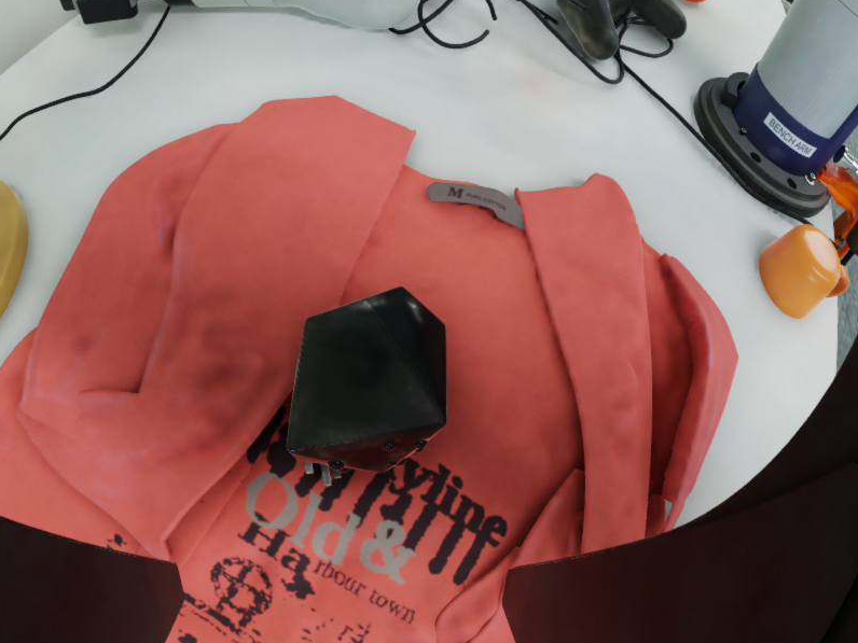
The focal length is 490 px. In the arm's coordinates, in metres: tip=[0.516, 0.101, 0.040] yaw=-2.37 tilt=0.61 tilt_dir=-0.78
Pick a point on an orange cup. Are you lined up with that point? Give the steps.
Orange cup: pixel (813, 268)
Going straight down, the gripper lands at: (353, 558)
Offset right in the picture ≈ 0.287 m
Offset up in the picture ≈ 0.119 m
Picture right, in the arm's axes = (cos(yaw), sin(yaw)) = (cos(-2.37), sin(-2.37)) = (-0.717, -0.697)
Picture up, in the arm's axes = (-sin(yaw), cos(yaw)) = (0.697, -0.717)
Move = offset right · picture right + offset up · picture up = 0.287 · (-0.717, -0.697) + 0.119 · (0.697, -0.717) = (-0.123, -0.285) m
Goal = tip + move = (0.516, 0.101) + (-0.123, -0.285) = (0.393, -0.184) m
Distance to move = √((-0.123)² + (-0.285)²) = 0.310 m
Lined up (within 0.02 m)? 0.310 ≥ 0.02, so no
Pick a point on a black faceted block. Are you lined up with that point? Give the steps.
Black faceted block: pixel (382, 353)
Going straight down, the gripper lands at: (353, 558)
Offset right in the picture ≈ 0.012 m
Offset up in the picture ≈ 0.079 m
Picture right, in the arm's axes = (cos(yaw), sin(yaw)) = (cos(-2.37), sin(-2.37)) = (-0.717, -0.697)
Picture up, in the arm's axes = (-sin(yaw), cos(yaw)) = (0.697, -0.717)
Move = offset right · picture right + offset up · picture up = 0.012 · (-0.717, -0.697) + 0.079 · (0.697, -0.717) = (0.046, -0.065) m
Goal = tip + move = (0.516, 0.101) + (0.046, -0.065) = (0.562, 0.036) m
Distance to move = √(0.046² + (-0.065)²) = 0.080 m
Lined up (within 0.02 m)? 0.080 ≥ 0.02, so no
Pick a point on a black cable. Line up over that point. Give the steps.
Black cable: pixel (121, 72)
Going straight down, the gripper lands at: (353, 558)
Offset right in the picture ≈ -0.199 m
Offset up in the picture ≈ 0.337 m
Picture right, in the arm's axes = (cos(yaw), sin(yaw)) = (cos(-2.37), sin(-2.37)) = (-0.717, -0.697)
Picture up, in the arm's axes = (-sin(yaw), cos(yaw)) = (0.697, -0.717)
Move = offset right · picture right + offset up · picture up = -0.199 · (-0.717, -0.697) + 0.337 · (0.697, -0.717) = (0.378, -0.103) m
Goal = tip + move = (0.516, 0.101) + (0.378, -0.103) = (0.894, -0.002) m
Distance to move = √(0.378² + (-0.103)²) = 0.392 m
Lined up before moving (within 0.02 m)? 0.392 ≥ 0.02, so no
